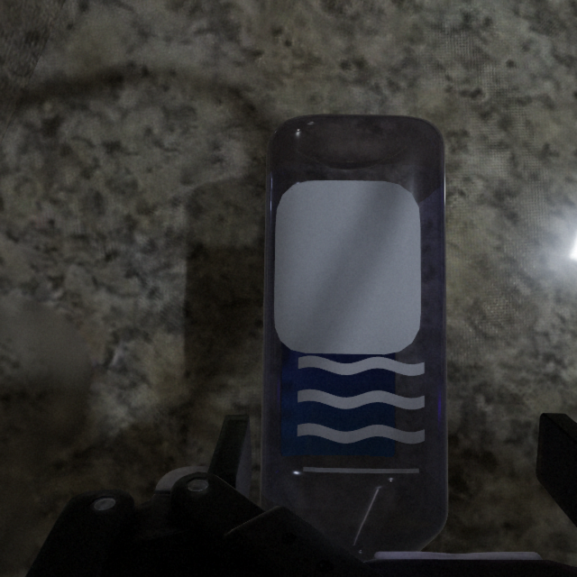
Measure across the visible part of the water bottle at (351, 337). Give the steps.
True size ≈ 5.8 cm
Opposite edges: (263, 337), (446, 337)
Size in pixels = 446 - 263 = 183 px
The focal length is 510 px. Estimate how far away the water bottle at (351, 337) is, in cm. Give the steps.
Depth = focal length * true size / size in pixels = 510 * 5.8 / 183 = 16.2 cm
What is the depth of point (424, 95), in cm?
22.5
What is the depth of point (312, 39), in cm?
22.7
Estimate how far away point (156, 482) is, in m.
0.212
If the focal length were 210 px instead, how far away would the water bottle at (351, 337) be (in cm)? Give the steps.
Depth = focal length * true size / size in pixels = 210 * 5.8 / 183 = 6.7 cm
